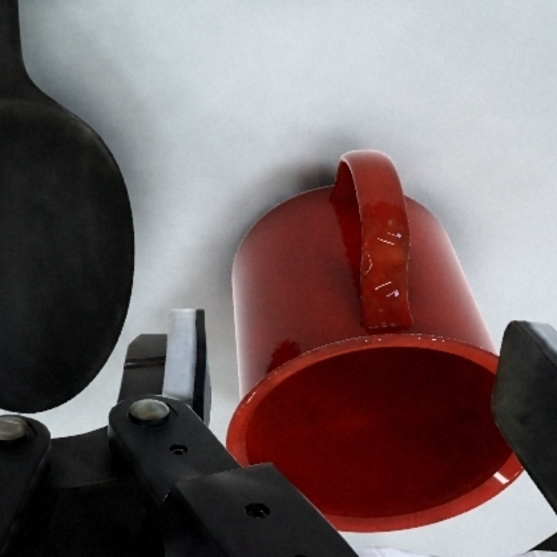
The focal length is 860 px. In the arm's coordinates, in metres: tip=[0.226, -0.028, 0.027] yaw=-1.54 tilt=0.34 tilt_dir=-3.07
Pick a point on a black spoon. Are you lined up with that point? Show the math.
Black spoon: at (23, 267)
Spot straight below the gripper: (289, 60)
Gap right in the picture ≈ -0.086 m
Gap up in the picture ≈ -0.073 m
Picture right, in the arm's axes = (cos(yaw), sin(yaw)) = (cos(-1.54), sin(-1.54)) = (0.031, -1.000)
Picture up, in the arm's axes = (-sin(yaw), cos(yaw)) = (1.000, 0.031)
Move = gap right × picture right + gap up × picture up = -0.086 × (0.031, -1.000) + (-0.073) × (1.000, 0.031) = (-0.076, 0.084) m
Goal = tip + move = (0.226, -0.028) + (-0.076, 0.084) = (0.150, 0.056) m
Distance to move = √((-0.076)² + 0.084²) = 0.113 m
Lined up (within 0.02 m)? 0.113 ≥ 0.02, so no
